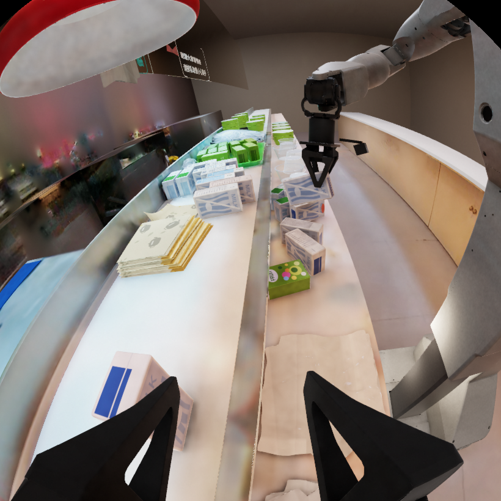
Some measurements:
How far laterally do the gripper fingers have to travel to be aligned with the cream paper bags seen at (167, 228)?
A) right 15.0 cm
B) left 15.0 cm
B
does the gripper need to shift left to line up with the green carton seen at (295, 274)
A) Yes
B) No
B
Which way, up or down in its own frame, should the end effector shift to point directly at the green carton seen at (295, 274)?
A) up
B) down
B
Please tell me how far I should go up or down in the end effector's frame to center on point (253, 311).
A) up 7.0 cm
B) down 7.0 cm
B
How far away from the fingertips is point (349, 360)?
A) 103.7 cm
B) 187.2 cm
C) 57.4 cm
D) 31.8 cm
D
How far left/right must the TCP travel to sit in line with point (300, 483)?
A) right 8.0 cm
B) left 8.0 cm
A
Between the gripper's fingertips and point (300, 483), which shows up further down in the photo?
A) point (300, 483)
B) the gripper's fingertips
A
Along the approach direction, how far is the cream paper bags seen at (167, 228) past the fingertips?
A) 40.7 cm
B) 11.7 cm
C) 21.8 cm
A
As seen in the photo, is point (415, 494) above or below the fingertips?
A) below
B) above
A
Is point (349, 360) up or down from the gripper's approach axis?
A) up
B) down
B
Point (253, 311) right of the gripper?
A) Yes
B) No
A
